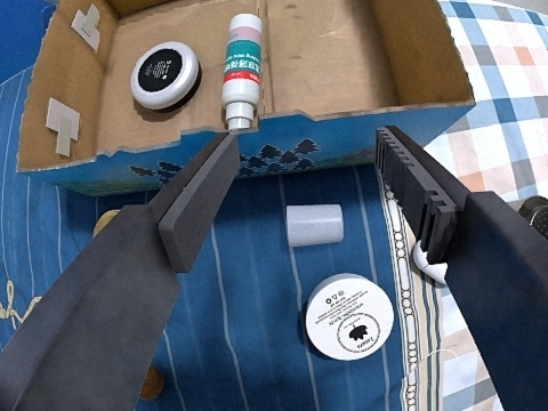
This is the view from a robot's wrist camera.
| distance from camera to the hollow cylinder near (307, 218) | 23 cm |
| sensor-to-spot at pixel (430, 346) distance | 23 cm |
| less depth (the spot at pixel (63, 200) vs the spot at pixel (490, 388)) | The spot at pixel (490, 388) |
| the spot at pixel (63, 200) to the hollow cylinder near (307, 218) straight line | 29 cm |
